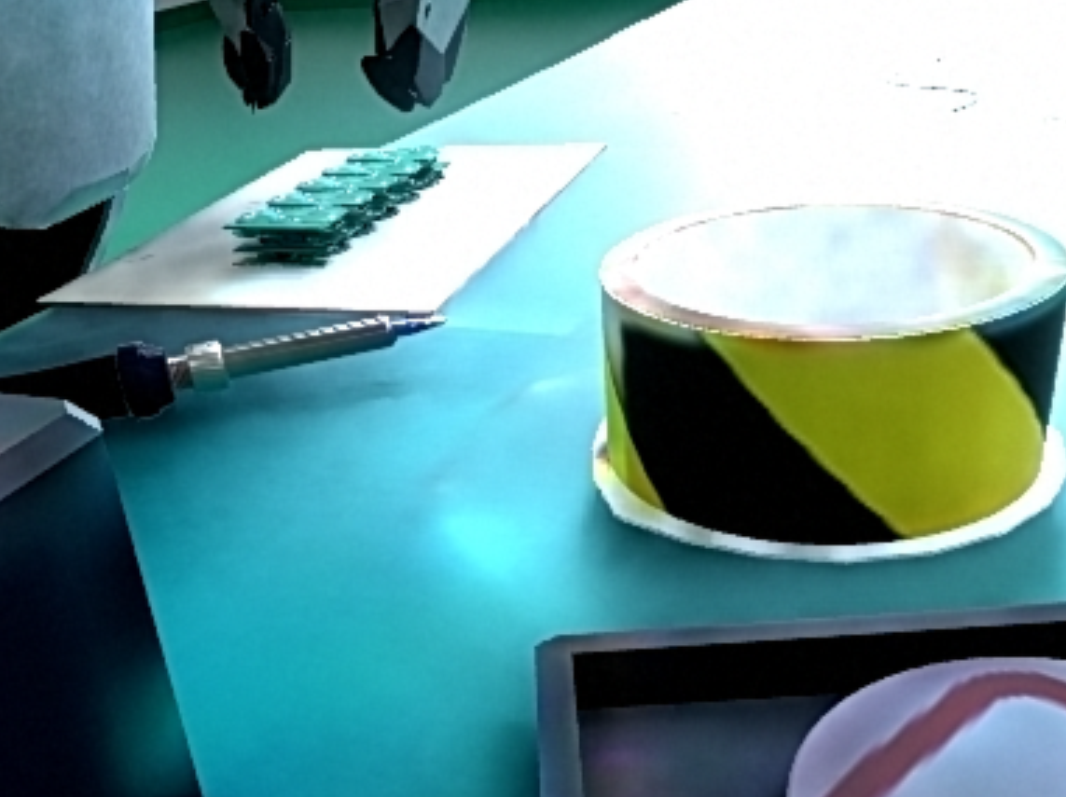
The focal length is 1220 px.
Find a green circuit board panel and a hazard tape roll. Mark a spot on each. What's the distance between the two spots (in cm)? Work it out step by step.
Green circuit board panel: pixel (348, 197), depth ≈ 42.1 cm
Hazard tape roll: pixel (740, 434), depth ≈ 21.6 cm
Offset across the image ≈ 13.7 cm
Depth offset = 42.1 − 21.6 = 20.5 cm
Straight-line distance = √(offset across the image² + depth offset²) = √(13.7² + 20.5²) = 24.7 cm
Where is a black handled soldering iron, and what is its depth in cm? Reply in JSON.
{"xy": [124, 390], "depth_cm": 29.6}
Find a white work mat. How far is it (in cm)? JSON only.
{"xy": [479, 219], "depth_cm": 43.1}
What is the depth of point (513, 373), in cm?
31.1
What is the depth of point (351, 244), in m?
0.41
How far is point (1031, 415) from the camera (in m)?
0.22
